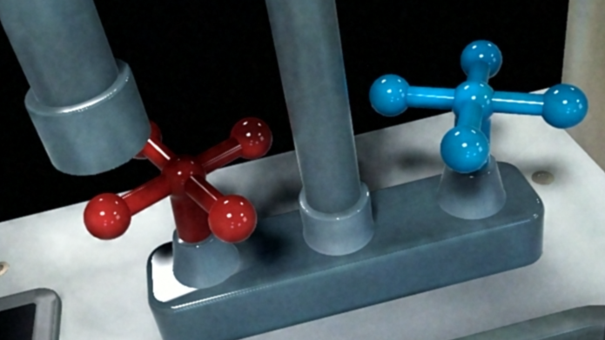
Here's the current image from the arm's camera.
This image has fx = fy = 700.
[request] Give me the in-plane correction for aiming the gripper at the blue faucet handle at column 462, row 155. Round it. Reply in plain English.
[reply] I'd say 0.05m to the right and 0.01m up.
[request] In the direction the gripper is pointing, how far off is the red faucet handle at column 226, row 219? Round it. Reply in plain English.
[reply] About 0.06m.
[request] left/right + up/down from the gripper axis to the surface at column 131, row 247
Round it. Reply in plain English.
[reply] Shift 0.06m to the left and 0.05m down.
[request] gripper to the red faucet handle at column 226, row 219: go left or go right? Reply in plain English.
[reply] The answer is left.
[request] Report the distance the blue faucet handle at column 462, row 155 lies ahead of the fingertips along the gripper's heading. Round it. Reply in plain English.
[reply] Around 0.07m forward.
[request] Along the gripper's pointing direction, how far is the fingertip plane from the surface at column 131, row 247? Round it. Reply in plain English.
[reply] Roughly 0.14m.
